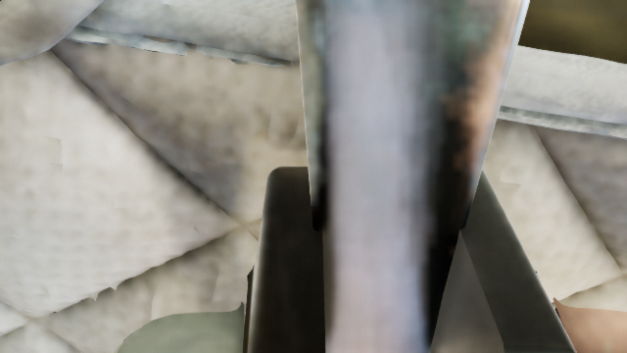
Operator: distance from camera to the surface at (558, 41)? Use m.
Robot: 0.118 m
Operator: How distant is the surface at (349, 330) from the surface at (234, 139)? Use m.
Robot: 0.035 m
Operator: Am I right that the surface at (511, 324) is closer to the camera than the surface at (349, 330), or not?
Robot: Yes
Operator: Depth reading at the surface at (305, 34)? Use m.
Robot: 0.060 m
Operator: I'm trying to figure out if the surface at (234, 139) or the surface at (459, 109) is closer to the camera. Which?
Robot: The surface at (459, 109)
Operator: What depth does the camera see the surface at (451, 314) at? Use m.
Robot: 0.080 m
Operator: How far would I have to move to get from the surface at (305, 34) to the surface at (558, 41) in a straight line? Use m.
Robot: 0.070 m
